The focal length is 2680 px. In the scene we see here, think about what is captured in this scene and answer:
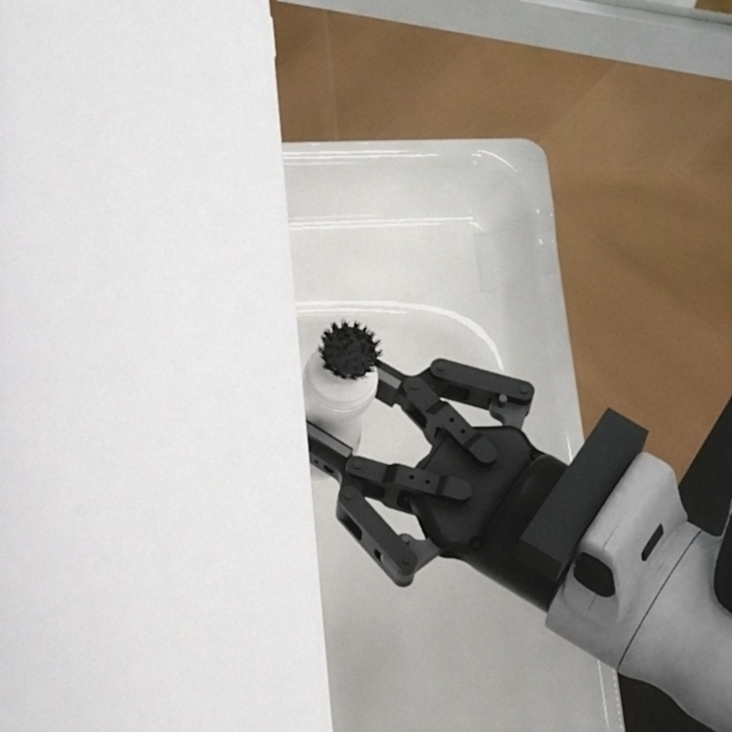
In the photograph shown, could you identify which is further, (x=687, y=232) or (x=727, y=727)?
(x=687, y=232)

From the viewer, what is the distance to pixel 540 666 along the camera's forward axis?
2047mm

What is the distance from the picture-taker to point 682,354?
9.931 feet

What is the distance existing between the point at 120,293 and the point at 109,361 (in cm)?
2.5

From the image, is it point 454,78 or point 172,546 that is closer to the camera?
point 172,546

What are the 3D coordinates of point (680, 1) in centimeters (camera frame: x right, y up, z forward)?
(19.7, 22.9, 168.3)

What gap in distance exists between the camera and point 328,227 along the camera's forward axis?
2181mm

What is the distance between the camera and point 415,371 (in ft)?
7.148

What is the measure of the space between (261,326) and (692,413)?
2.168 m

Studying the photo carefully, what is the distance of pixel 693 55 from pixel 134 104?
34.66 inches

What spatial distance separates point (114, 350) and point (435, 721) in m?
1.288

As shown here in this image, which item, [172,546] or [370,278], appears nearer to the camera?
[172,546]

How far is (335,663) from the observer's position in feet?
7.076

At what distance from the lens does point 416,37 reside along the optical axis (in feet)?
10.365

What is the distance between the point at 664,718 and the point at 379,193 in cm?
79.1

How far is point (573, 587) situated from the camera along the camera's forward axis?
4.578 feet

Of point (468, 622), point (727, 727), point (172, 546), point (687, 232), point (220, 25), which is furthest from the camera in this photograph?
point (687, 232)

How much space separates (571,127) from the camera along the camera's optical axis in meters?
3.134

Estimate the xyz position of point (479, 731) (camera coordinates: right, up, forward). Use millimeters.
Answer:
(88, -283, 2075)

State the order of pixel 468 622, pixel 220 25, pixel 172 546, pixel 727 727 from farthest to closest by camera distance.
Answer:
pixel 468 622 > pixel 727 727 > pixel 220 25 > pixel 172 546

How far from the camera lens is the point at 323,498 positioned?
2.199 metres

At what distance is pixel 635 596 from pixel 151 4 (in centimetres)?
57.9

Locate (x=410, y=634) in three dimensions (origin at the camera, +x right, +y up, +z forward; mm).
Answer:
(35, -214, 2144)
